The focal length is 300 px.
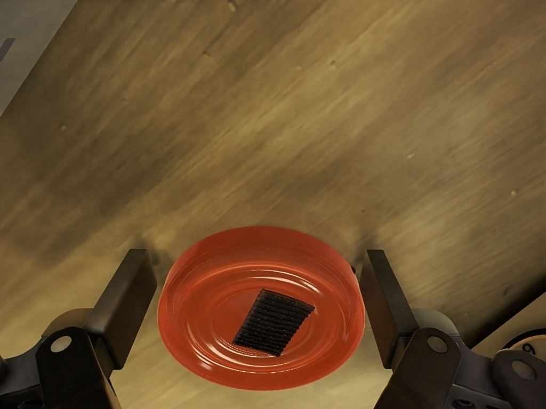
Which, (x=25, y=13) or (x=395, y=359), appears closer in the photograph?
(x=25, y=13)

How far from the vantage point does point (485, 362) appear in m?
0.081

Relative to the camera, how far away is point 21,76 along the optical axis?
9.1cm

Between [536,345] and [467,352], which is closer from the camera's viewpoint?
[467,352]

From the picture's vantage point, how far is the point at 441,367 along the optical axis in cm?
7.4

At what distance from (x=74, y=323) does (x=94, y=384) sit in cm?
2.9

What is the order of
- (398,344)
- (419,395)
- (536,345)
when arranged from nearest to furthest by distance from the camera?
(419,395) < (398,344) < (536,345)

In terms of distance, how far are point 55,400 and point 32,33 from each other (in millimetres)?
91

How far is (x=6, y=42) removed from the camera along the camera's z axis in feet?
0.241

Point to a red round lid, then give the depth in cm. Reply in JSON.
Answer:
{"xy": [249, 308], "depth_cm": 13.1}

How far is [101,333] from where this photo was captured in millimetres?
88

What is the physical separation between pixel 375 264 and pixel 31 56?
12.8cm

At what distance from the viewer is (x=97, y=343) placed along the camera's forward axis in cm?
8.7

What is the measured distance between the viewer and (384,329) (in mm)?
98

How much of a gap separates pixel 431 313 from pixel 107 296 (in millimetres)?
104

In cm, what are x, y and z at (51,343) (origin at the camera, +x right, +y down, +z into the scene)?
(-5.9, 3.7, 8.1)

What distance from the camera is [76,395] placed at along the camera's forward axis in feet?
0.225

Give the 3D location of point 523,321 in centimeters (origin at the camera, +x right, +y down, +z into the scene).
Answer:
(10.7, 5.0, 12.8)
